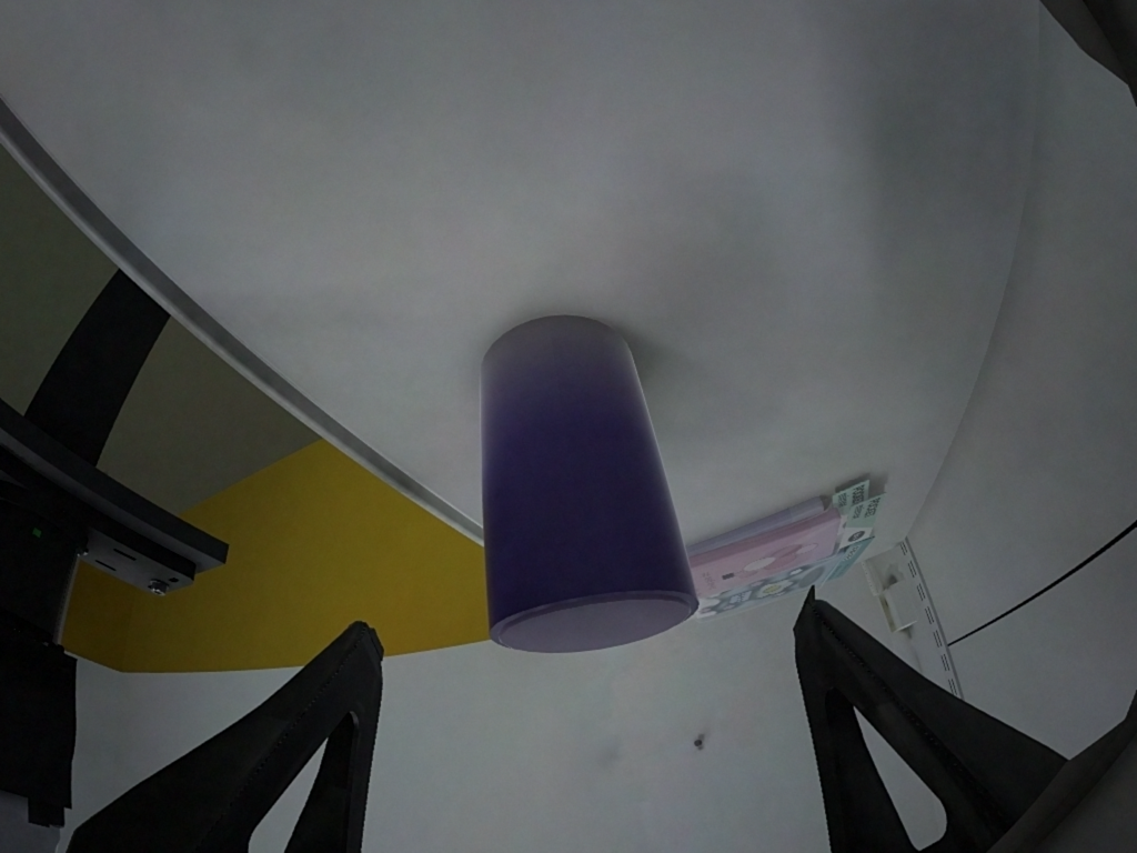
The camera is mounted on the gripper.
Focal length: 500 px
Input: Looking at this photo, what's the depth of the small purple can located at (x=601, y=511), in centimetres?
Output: About 10.7cm
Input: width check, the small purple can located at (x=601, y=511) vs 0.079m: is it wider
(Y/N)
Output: N
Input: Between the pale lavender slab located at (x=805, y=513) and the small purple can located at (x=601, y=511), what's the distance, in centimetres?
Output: About 21.6cm
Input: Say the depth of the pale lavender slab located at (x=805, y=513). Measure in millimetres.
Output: About 273mm
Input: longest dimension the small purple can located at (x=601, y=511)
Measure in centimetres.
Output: About 9.4cm
